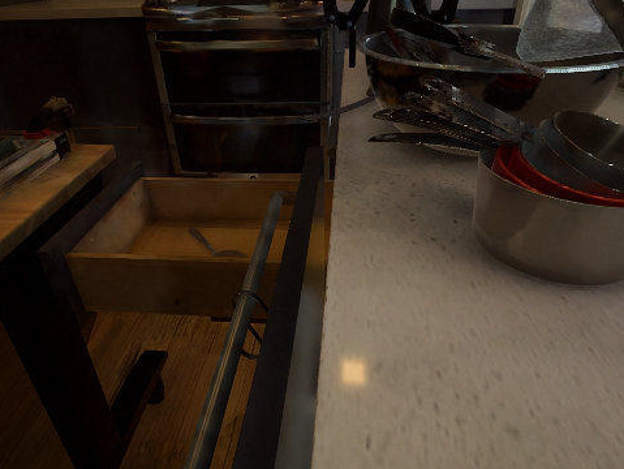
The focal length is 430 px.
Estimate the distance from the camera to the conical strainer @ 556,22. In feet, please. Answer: 0.9 feet
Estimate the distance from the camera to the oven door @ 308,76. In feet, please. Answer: 5.8 feet
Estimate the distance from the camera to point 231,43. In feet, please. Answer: 5.4 feet
